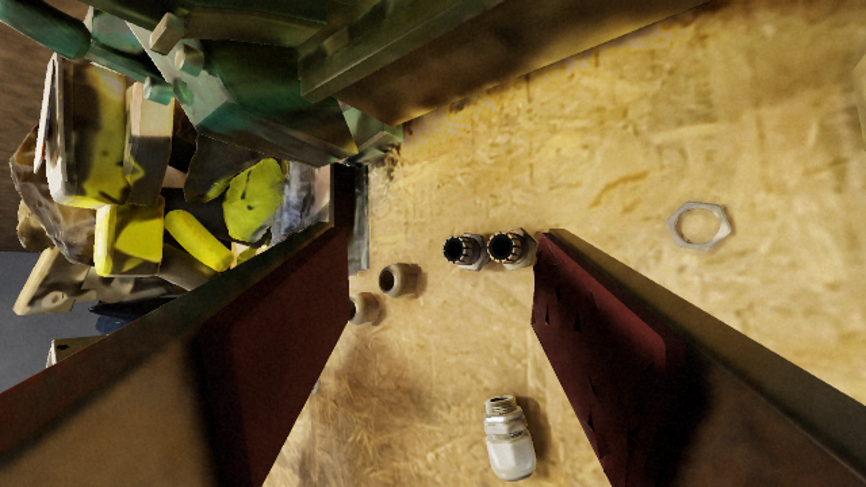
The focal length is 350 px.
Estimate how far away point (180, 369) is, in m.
0.031
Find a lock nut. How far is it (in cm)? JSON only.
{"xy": [704, 206], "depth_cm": 18.8}
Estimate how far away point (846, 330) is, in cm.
15.7
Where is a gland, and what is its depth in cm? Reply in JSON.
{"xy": [502, 441], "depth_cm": 21.8}
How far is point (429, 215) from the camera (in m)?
0.305
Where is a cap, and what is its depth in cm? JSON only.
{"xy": [401, 273], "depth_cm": 29.1}
